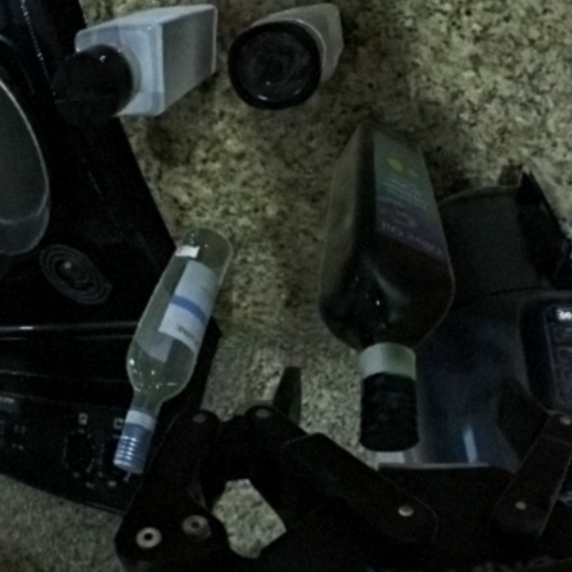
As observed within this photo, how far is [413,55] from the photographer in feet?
0.971

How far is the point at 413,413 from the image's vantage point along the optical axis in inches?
6.80

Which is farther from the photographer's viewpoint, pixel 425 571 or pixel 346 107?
pixel 346 107

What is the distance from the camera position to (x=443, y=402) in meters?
0.267

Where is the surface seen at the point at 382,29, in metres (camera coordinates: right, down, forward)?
(0.077, -0.238, 0.284)

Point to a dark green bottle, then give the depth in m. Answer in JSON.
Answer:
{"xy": [390, 274], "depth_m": 0.205}

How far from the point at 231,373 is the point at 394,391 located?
46.1 centimetres

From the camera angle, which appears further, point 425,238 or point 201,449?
point 425,238

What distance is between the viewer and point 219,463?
0.102 metres

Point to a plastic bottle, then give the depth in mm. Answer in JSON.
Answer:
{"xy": [85, 88], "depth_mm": 202}

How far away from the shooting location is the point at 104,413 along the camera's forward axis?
47.6 cm

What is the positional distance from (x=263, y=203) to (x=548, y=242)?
0.317m

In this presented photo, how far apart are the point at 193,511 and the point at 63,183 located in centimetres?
45.8

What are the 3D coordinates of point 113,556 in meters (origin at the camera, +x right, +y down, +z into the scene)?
(-0.275, 0.381, 0.418)

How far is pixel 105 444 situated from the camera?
16.68 inches

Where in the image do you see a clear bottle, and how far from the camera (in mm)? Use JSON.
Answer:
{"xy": [158, 355], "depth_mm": 351}

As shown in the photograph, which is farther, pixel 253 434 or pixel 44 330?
pixel 44 330

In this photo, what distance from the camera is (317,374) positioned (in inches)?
22.32

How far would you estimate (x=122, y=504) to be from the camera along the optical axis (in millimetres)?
406

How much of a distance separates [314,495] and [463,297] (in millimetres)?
250

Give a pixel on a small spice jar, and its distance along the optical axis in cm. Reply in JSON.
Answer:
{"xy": [276, 67], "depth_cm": 18.0}
